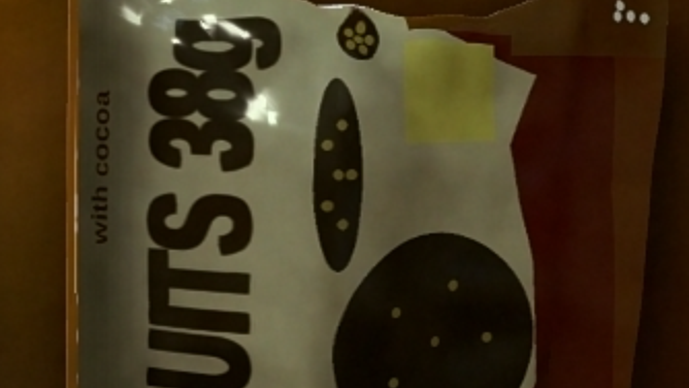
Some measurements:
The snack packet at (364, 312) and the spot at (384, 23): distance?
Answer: 3.4 cm
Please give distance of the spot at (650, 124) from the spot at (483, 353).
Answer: 3.5 cm
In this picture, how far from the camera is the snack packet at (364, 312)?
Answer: 17.2 cm
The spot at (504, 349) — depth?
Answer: 18.5 cm
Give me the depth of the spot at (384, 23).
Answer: 18.2 cm
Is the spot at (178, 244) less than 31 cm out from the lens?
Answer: yes
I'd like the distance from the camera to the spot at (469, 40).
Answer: 18.4 cm
